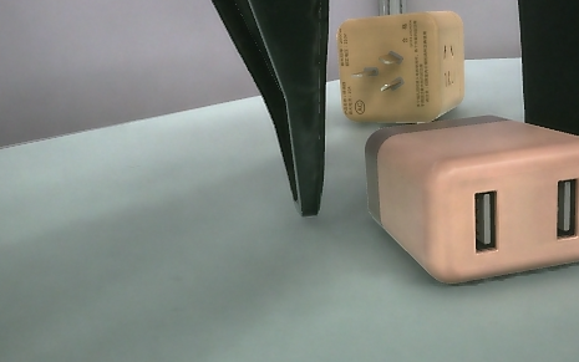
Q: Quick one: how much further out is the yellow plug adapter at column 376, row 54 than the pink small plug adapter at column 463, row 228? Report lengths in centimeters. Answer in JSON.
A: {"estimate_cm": 18.5}
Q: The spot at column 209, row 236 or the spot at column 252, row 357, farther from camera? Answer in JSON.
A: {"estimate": "spot at column 209, row 236"}
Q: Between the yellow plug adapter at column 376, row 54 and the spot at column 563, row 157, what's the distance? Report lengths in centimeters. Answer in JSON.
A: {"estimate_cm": 19.5}
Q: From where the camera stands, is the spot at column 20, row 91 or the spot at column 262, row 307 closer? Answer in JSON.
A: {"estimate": "spot at column 262, row 307"}
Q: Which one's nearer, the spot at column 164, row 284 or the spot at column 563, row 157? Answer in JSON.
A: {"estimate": "spot at column 563, row 157"}
